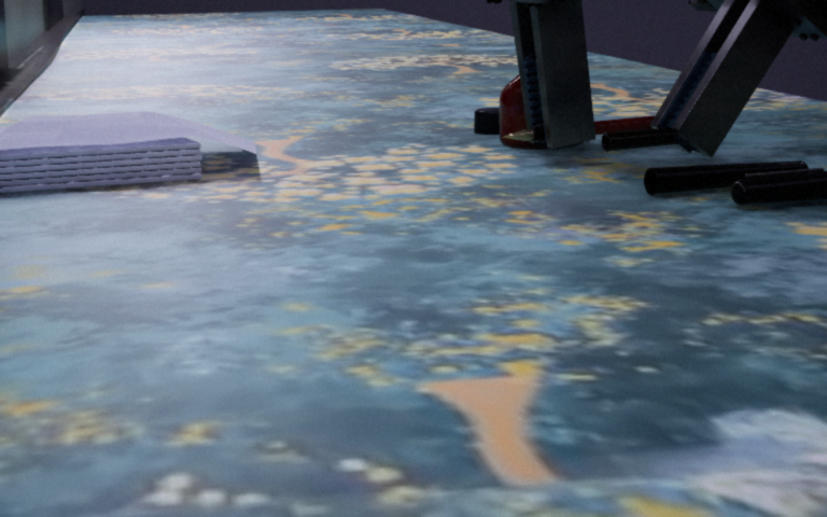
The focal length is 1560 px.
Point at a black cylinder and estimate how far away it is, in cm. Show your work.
Location: (663, 136)
Endpoints: (602, 142), (675, 136)
Size in pixels = √((675 - 602)² + (142 - 136)²) = 73 px
True size ≈ 3.4 cm
Depth = focal length · true size / size in pixels = 1560 · 3.4 / 73 = 72.7 cm
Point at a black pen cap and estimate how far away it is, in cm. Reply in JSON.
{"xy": [758, 194], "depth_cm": 61.9}
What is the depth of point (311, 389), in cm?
37.7
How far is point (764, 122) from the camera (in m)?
0.923
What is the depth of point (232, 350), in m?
0.415
